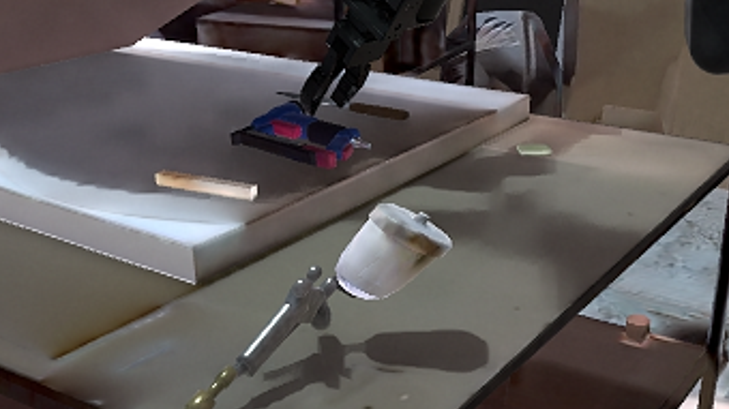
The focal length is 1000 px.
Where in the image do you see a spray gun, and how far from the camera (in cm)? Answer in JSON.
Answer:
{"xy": [384, 258], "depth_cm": 102.1}

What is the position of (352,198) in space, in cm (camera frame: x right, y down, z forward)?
(-1.8, -0.9, 149.0)

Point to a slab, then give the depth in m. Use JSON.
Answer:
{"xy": [43, 138], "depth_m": 1.675}

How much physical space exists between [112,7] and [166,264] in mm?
849

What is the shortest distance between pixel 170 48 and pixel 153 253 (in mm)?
1173

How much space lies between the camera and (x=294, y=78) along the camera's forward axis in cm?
206.7

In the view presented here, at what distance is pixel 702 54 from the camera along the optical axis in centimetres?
131.6

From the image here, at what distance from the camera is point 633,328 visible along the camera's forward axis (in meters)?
1.936

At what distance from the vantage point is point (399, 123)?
5.723 ft

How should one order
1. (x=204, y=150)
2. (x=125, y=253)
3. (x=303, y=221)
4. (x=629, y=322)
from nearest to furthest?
(x=125, y=253), (x=303, y=221), (x=204, y=150), (x=629, y=322)

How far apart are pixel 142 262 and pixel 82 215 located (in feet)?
0.386

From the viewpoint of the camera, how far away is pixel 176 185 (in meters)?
1.431

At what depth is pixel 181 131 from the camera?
170.5 centimetres

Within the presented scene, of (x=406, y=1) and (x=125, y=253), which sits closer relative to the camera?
(x=125, y=253)

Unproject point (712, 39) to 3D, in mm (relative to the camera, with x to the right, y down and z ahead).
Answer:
(446, -211, 1300)

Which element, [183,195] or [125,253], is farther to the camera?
[183,195]

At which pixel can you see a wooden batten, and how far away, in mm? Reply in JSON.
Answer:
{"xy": [170, 178], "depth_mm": 1432}

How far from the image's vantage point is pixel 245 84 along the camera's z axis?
201.7 centimetres

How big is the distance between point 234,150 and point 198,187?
19.6cm

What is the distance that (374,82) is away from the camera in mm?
2027
